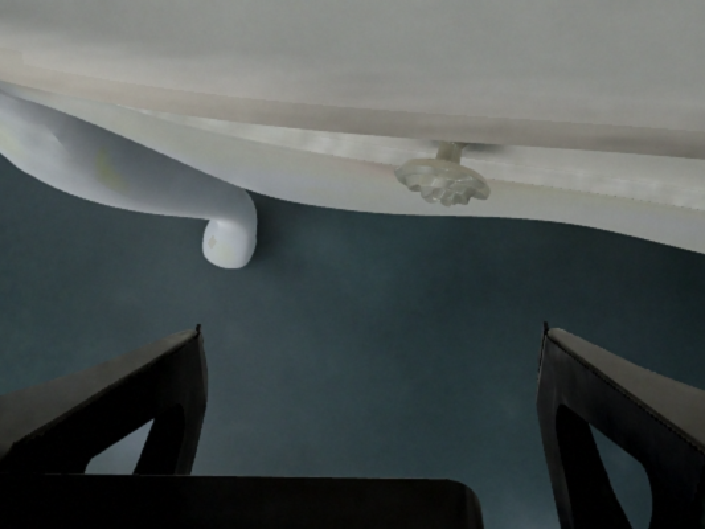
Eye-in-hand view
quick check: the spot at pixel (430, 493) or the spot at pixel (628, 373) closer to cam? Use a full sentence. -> Of the spot at pixel (430, 493) and the spot at pixel (628, 373), the one in front from the camera's view is the spot at pixel (430, 493).
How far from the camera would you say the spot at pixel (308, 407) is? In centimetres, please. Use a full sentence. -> The spot at pixel (308, 407) is at a depth of 89.1 centimeters.
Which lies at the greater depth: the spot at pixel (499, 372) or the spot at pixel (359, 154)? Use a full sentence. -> Ranking the spot at pixel (499, 372) and the spot at pixel (359, 154) by depth, the farther comes out as the spot at pixel (499, 372).
